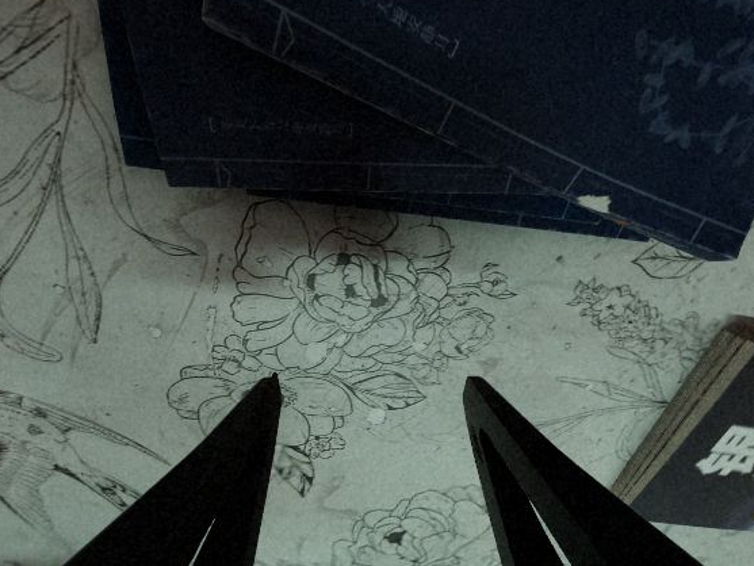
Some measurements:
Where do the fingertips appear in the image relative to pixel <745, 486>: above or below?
above
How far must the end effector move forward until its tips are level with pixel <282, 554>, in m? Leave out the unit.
0.006
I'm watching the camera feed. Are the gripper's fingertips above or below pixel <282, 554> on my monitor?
above
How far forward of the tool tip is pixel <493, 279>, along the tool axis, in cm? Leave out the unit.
5.9
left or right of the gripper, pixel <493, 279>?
right
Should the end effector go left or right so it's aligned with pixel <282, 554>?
left
